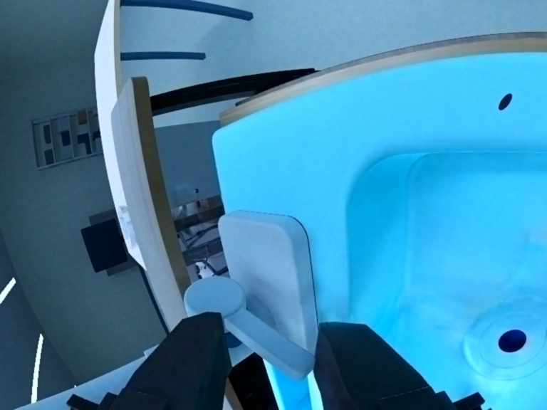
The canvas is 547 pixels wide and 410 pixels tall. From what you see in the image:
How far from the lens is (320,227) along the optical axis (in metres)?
0.089

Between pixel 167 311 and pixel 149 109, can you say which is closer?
pixel 149 109

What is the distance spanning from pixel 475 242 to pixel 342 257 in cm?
7.4

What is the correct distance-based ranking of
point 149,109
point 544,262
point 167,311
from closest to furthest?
point 544,262, point 149,109, point 167,311

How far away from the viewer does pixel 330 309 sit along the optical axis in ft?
0.314

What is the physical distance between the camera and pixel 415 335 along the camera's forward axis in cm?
12.9

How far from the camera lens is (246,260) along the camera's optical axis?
113 mm

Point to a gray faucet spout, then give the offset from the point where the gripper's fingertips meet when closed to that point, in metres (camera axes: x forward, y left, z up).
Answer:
[256, 330], offset (0.007, 0.005, 0.001)

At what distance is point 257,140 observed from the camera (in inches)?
3.92

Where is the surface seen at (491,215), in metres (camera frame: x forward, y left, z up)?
(0.086, -0.100, -0.005)

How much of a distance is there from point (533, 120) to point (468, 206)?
0.238ft

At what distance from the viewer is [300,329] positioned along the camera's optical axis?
0.099m

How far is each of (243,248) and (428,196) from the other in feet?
0.303

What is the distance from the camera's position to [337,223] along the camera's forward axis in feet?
0.271

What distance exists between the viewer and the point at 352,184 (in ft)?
0.248

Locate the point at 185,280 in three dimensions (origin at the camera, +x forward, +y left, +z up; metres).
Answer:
(0.213, 0.079, -0.068)

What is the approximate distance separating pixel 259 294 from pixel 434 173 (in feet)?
0.331

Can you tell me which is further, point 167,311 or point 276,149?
point 167,311
